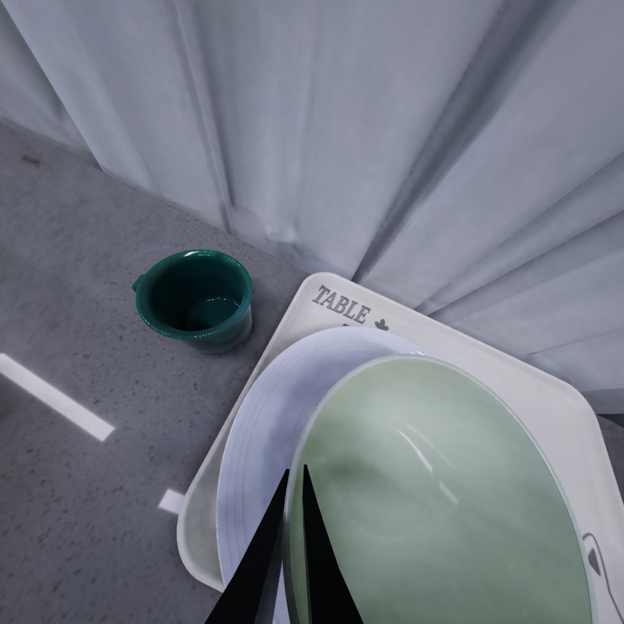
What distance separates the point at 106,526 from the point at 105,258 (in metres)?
0.240

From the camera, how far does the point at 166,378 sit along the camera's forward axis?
0.593 ft

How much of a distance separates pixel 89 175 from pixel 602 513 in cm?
70.4

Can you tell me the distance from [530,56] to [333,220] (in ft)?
0.502

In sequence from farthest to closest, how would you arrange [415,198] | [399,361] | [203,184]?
1. [203,184]
2. [415,198]
3. [399,361]

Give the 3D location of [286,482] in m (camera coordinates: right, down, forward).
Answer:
(-0.011, 0.075, 0.088)

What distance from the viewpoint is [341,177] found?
18.5 centimetres

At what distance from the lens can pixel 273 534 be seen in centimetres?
6.9

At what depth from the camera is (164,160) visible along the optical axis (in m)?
0.233

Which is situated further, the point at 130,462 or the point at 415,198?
the point at 415,198

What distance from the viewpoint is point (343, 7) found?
120 millimetres

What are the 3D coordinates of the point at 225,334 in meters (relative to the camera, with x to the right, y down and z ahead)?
(-0.069, 0.018, 0.159)

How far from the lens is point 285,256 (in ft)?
1.148

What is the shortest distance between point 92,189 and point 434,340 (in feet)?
1.579

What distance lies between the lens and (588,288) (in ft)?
0.566

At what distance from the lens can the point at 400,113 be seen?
0.443 ft
